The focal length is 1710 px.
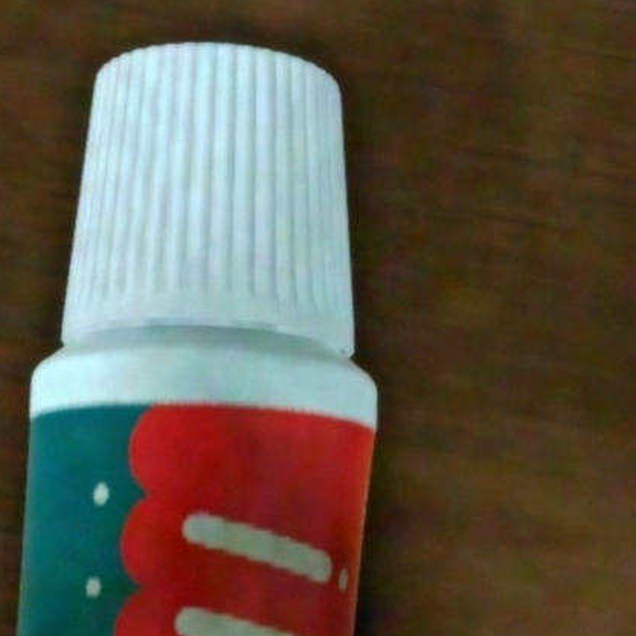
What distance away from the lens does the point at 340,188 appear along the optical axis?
0.105 meters

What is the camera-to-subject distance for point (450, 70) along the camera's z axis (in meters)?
0.119

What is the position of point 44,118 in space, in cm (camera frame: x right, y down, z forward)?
(-1.9, -1.4, 11.8)

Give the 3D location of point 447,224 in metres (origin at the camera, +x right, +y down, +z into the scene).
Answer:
(0.009, -0.006, 0.117)

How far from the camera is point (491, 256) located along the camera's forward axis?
0.381ft

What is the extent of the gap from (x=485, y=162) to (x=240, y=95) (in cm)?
2.4

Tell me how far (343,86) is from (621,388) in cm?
2.8

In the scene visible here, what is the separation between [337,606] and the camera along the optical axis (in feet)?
0.314

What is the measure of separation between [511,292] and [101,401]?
0.033 m

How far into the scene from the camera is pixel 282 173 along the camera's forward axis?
0.100m

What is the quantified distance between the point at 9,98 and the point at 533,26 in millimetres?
36

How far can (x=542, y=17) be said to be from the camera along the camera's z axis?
12.0cm

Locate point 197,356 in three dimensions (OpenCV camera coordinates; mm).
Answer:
(-7, 2, 94)

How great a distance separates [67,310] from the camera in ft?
0.335

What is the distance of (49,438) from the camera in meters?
0.097

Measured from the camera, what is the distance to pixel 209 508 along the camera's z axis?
0.301 feet
